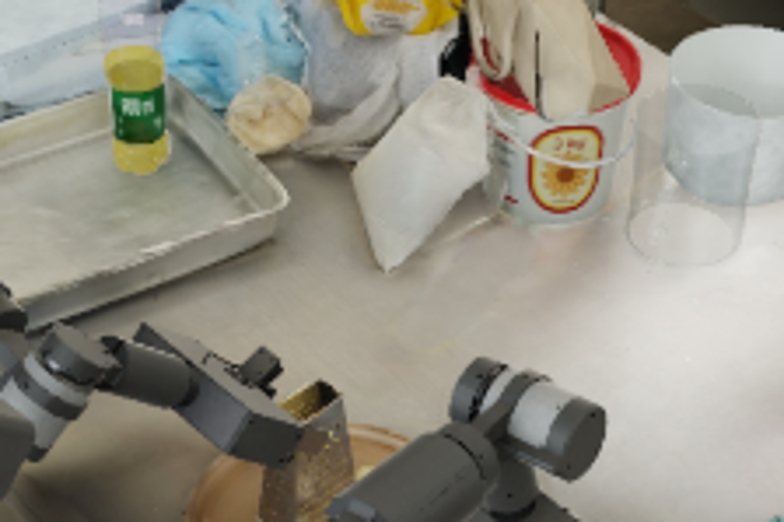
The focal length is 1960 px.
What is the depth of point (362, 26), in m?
2.300
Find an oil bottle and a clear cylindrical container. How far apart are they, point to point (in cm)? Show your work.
Oil bottle: at (138, 57), depth ~ 226.2 cm
Clear cylindrical container: at (698, 141), depth ~ 230.3 cm
Offset across the image ~ 66.1 cm
Depth offset = 230.3 - 226.2 = 4.1 cm
Distance = sqrt(offset across the image**2 + depth offset**2) = sqrt(66.1**2 + 4.1**2) = 66.2 cm
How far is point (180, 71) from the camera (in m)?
2.492
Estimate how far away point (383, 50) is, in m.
2.307
